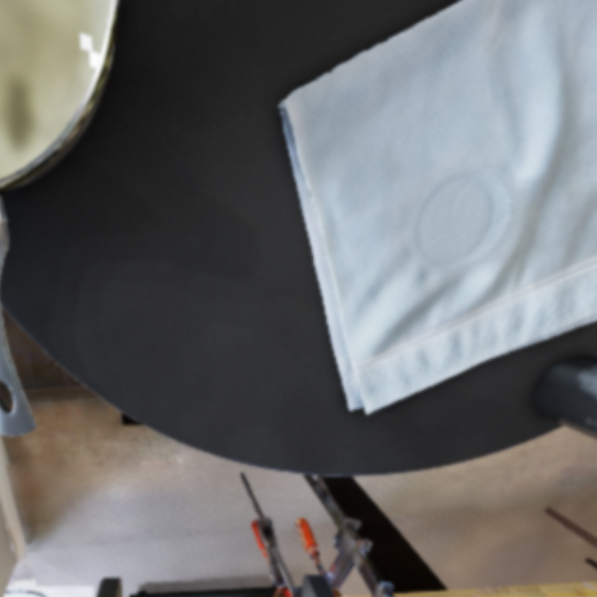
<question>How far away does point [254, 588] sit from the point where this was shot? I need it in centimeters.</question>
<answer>The z-distance from the camera to point [254, 588] is 130.0 cm.</answer>
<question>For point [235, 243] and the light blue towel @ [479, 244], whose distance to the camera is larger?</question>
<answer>Of point [235, 243] and the light blue towel @ [479, 244], the camera is farther from the light blue towel @ [479, 244].</answer>
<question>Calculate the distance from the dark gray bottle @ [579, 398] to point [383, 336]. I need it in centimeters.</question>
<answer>The distance of the dark gray bottle @ [579, 398] from point [383, 336] is about 23.6 cm.</answer>
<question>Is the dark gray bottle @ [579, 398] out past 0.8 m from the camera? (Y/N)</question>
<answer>N</answer>
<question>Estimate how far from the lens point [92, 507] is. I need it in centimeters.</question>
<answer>The z-distance from the camera to point [92, 507] is 105.4 cm.</answer>
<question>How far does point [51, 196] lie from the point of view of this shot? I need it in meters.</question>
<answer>Point [51, 196] is at a depth of 0.329 m.</answer>
